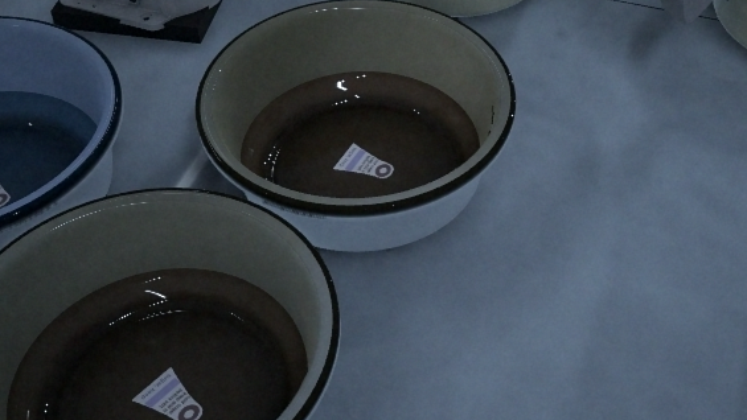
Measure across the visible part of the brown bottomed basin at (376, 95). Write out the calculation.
True size ≈ 33.7 cm
Edges: (244, 31), (473, 194)
Apparent size = √((473 − 244)² + (194 − 31)²) = 281 px
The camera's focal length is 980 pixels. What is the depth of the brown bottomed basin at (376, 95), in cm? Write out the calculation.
Depth = focal length × true size ÷ apparent size = 980 × 33.7 ÷ 281 = 117.5 cm
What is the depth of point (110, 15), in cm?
130.8
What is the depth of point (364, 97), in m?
1.247
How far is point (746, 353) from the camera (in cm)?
101.9
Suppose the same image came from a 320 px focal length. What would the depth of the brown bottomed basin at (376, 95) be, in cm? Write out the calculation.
Depth = focal length × true size ÷ apparent size = 320 × 33.7 ÷ 281 = 38.4 cm
